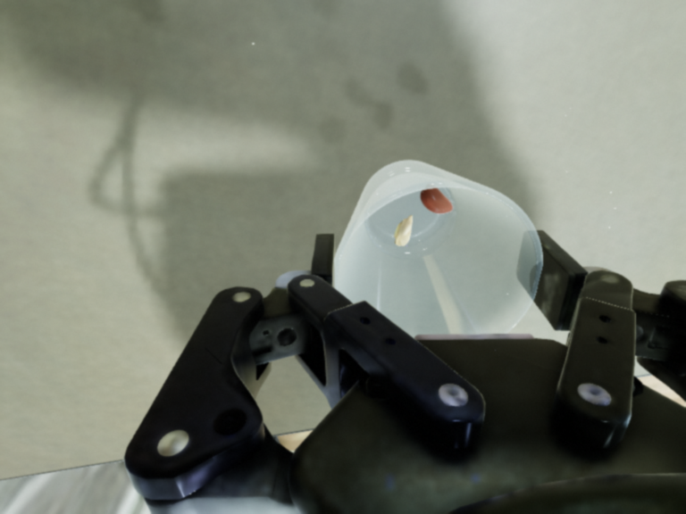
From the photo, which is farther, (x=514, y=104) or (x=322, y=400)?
(x=322, y=400)

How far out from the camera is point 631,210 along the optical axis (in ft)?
0.80

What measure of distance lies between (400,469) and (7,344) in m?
0.34

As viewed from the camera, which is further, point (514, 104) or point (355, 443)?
point (514, 104)

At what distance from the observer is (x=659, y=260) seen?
0.847 ft

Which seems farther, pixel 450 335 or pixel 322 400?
pixel 322 400

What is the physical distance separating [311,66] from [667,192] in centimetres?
22.1

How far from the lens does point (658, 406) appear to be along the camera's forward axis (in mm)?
77

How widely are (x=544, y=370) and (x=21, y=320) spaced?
1.092 ft

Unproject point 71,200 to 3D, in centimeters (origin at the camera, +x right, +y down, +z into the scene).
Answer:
(-16.4, -3.4, 23.9)

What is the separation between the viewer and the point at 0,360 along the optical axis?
0.30 metres

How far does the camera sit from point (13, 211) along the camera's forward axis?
24.2cm

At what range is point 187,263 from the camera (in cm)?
25.9

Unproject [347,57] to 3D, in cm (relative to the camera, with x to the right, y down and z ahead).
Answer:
(0.2, -10.3, 20.4)

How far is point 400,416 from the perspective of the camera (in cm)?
7.6

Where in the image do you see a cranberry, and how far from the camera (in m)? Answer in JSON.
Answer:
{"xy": [445, 205], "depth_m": 0.194}

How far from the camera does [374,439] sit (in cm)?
7.2

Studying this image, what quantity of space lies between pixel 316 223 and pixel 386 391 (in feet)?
0.57
